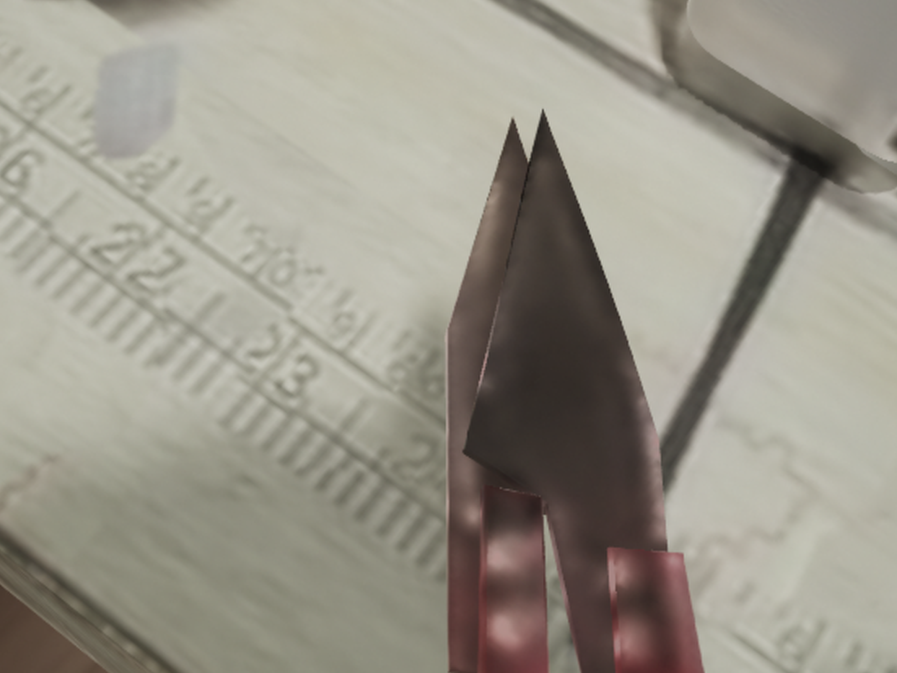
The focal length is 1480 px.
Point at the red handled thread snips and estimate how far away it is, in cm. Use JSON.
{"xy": [565, 458], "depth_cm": 11.4}
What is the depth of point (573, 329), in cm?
12.0
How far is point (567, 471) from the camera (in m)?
0.11
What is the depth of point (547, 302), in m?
0.12
